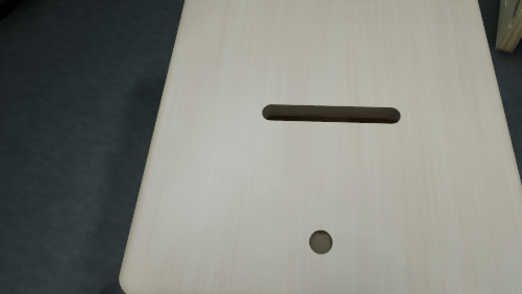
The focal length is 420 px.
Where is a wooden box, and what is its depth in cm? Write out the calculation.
Position in the image: (384, 157)
Opposite edges: (146, 164), (516, 164)
Size in the image = 516 - 146 = 370 px
Real size ~ 14.6 cm
Depth = focal length * real size / size in the image = 420 * 14.6 / 370 = 16.6 cm
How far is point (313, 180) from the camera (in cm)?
16.1
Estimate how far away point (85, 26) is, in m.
0.35
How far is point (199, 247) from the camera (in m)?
0.15
